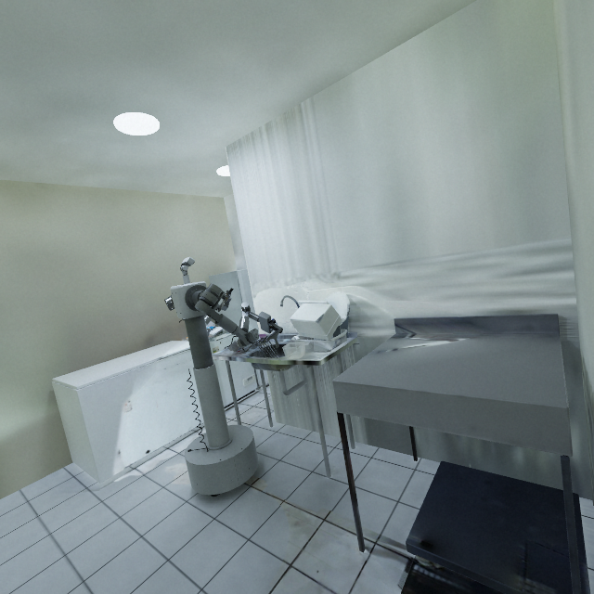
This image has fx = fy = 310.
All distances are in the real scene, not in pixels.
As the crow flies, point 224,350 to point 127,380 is 0.85 m.
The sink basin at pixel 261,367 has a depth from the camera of 2.43 m.
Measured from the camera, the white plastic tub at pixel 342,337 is 2.27 m away.
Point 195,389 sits 3.22 m from the camera.
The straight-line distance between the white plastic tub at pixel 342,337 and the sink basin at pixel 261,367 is 0.67 m.
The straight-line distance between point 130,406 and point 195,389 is 0.64 m.
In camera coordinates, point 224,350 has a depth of 2.80 m.
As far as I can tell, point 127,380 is 2.71 m from the camera.
